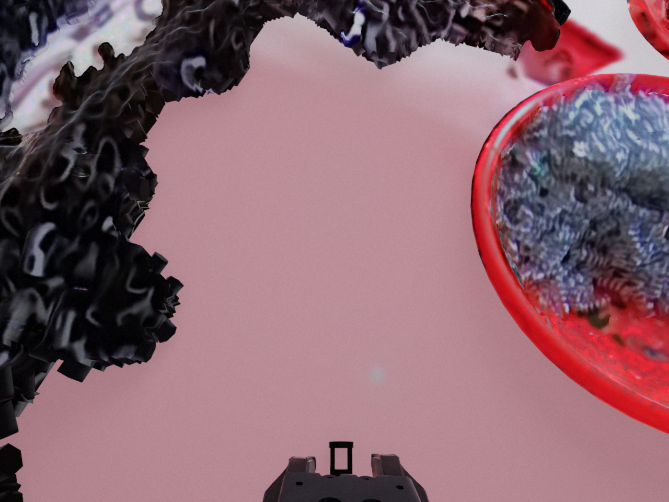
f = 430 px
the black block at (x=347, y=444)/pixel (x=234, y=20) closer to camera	the black block at (x=347, y=444)
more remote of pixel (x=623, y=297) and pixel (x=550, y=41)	pixel (x=550, y=41)
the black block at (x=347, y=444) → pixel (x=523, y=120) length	219 millimeters
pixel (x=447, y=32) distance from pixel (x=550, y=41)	76 millimeters
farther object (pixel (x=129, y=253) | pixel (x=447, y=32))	pixel (x=447, y=32)
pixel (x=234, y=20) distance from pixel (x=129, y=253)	184 millimeters
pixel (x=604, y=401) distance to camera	200 millimeters
